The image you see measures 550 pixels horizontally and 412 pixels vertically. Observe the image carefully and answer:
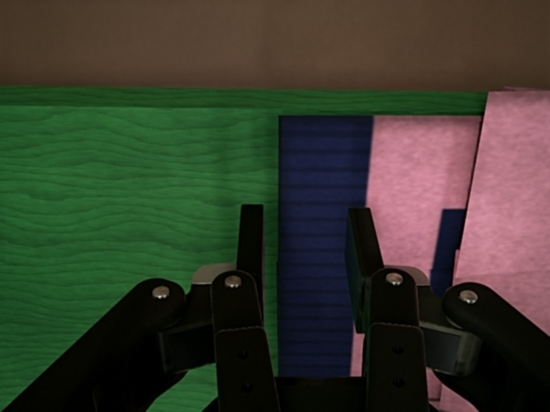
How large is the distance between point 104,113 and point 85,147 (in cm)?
1.6

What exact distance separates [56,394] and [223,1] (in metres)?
0.19

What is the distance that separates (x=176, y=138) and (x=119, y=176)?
0.03 m

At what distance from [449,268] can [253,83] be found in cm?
12.4

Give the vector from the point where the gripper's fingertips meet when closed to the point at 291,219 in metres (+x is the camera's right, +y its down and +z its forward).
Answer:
(-0.003, -0.003, 0.022)

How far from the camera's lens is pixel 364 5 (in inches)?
10.16

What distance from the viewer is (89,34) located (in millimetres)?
265

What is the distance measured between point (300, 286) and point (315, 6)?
124 mm

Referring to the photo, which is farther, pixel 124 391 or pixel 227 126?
pixel 227 126

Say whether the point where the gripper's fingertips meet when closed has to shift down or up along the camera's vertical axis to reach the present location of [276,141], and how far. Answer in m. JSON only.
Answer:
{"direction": "up", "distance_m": 0.031}

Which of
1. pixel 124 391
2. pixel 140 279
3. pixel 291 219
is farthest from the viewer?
pixel 140 279

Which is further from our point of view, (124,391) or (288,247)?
(288,247)

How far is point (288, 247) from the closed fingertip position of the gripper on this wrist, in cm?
3.0

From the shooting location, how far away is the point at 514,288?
0.22 meters

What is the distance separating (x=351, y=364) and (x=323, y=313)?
32 mm

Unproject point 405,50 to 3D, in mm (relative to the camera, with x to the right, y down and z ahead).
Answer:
(60, -72, 269)

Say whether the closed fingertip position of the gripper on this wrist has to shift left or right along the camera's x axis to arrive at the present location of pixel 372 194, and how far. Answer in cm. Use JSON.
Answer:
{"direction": "right", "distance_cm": 2.6}

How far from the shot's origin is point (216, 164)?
0.21 meters

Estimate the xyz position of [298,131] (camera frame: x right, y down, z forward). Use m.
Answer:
(0.008, -0.026, 0.199)

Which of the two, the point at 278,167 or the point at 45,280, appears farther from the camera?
the point at 45,280

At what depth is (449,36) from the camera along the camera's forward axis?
26.5 cm

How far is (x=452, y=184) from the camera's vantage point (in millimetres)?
210

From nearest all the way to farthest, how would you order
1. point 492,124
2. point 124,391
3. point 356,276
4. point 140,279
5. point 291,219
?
point 124,391, point 356,276, point 492,124, point 291,219, point 140,279

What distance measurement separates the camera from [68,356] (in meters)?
0.13

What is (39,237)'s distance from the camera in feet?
0.75

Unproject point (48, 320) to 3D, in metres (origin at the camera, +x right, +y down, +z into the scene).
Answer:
(-0.098, 0.050, 0.251)

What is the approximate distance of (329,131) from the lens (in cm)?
19.9
